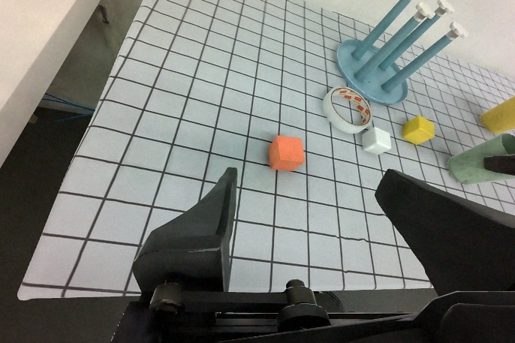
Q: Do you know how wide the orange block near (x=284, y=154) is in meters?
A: 0.047
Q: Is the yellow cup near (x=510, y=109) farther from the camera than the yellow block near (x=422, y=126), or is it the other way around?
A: yellow cup
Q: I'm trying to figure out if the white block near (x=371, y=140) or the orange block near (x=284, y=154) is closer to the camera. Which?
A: orange block
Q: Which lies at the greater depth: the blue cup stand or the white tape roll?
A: blue cup stand
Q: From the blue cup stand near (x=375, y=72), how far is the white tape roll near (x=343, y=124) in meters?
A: 0.218
